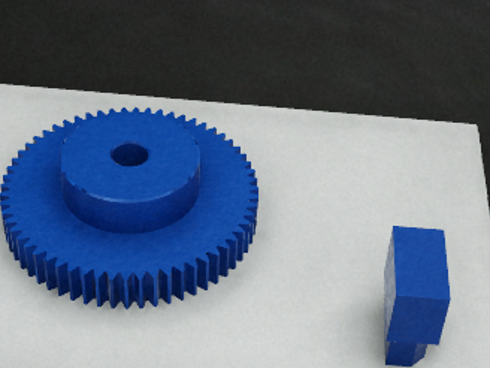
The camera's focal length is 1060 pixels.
Query: Teleop here, how wide is the large blue gear @ (64,199) so I can set the jaws, in centimetres? No need to be exact. Reply in plain English.
Result: Around 6 centimeters across.
